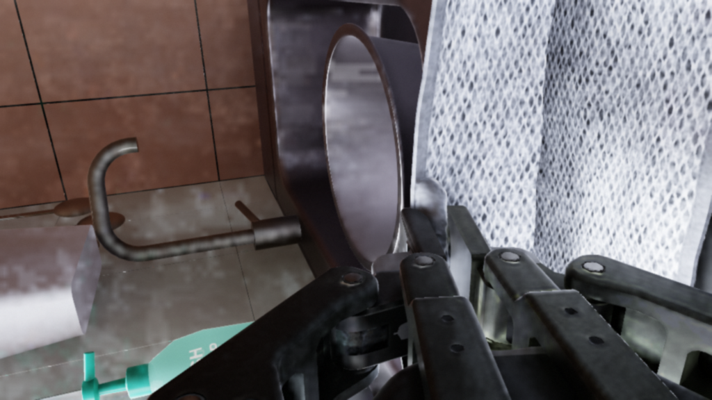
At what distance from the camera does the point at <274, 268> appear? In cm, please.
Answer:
Estimated at 75.1 centimeters.
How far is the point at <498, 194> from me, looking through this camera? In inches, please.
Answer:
7.0 inches from the camera.
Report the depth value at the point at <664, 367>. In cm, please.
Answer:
11.0 centimeters.
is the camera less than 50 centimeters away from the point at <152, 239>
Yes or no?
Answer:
no
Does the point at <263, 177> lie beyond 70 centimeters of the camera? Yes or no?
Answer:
yes
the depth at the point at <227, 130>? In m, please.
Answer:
Somewhere near 1.059 meters.
